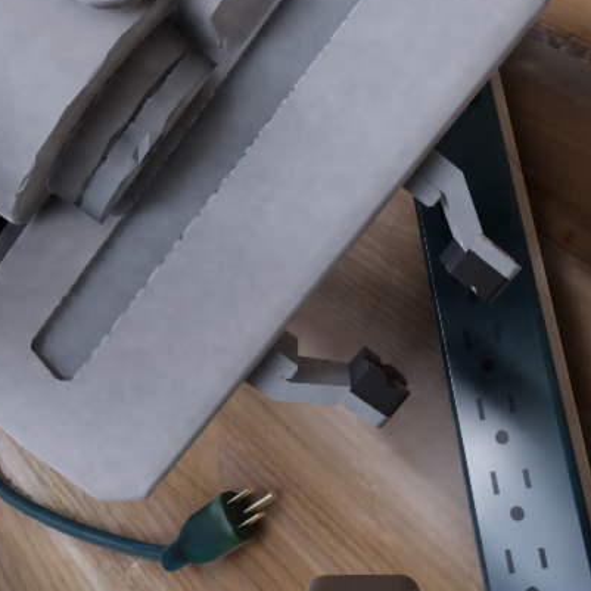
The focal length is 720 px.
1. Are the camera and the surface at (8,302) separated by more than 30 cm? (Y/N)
N
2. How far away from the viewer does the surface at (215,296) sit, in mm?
202 mm
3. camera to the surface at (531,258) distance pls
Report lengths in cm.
28.6 cm
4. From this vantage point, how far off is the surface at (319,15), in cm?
18.0 cm
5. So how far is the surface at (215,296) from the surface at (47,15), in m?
0.082 m
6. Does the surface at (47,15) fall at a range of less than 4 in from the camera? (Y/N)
N
